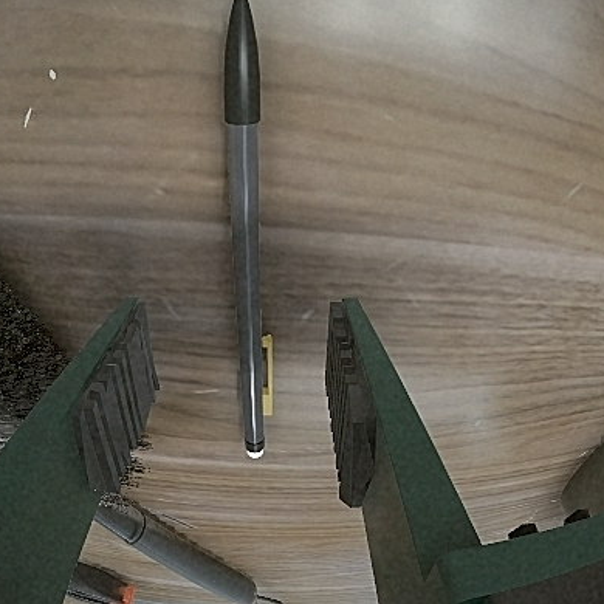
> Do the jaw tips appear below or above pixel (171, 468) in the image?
above
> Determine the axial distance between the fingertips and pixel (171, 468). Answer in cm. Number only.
3.2
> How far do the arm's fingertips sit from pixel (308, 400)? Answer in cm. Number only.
5.0
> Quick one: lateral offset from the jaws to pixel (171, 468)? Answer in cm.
left: 3.6
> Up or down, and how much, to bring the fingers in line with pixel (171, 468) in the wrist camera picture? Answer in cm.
down: 8.4
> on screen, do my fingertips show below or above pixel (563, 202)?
below
